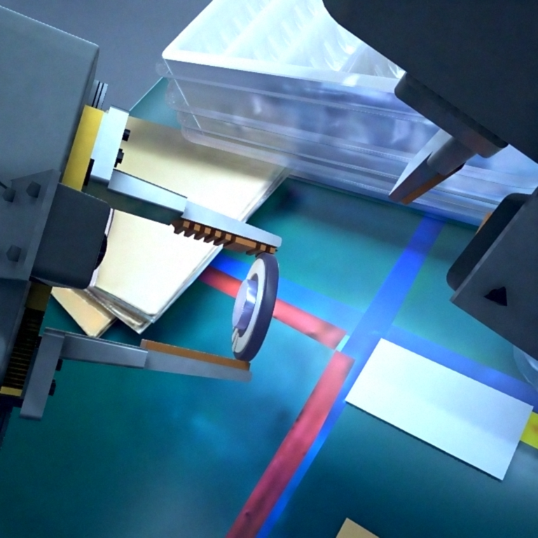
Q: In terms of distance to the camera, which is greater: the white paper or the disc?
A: the white paper
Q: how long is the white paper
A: 3.9 inches
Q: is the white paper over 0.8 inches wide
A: yes
